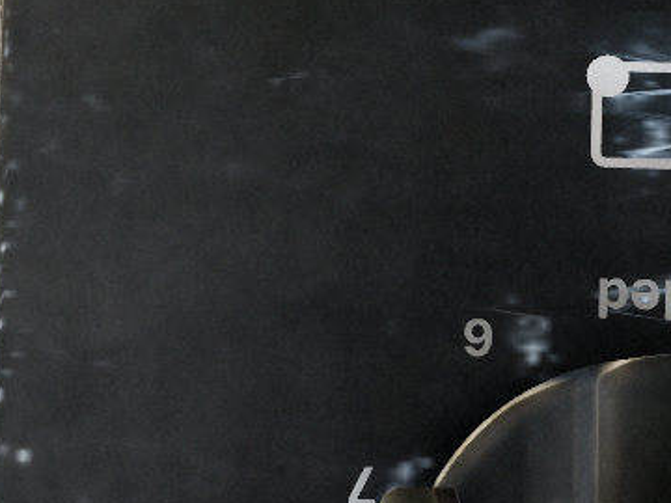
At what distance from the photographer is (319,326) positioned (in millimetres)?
205

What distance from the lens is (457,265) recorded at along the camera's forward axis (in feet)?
0.676

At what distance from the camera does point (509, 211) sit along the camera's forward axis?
0.677ft

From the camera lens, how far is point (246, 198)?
0.679ft

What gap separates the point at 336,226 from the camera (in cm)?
20.6

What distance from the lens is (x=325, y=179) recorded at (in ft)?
0.679

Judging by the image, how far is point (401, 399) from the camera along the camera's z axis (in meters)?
0.204

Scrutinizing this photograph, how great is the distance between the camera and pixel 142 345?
0.674 feet
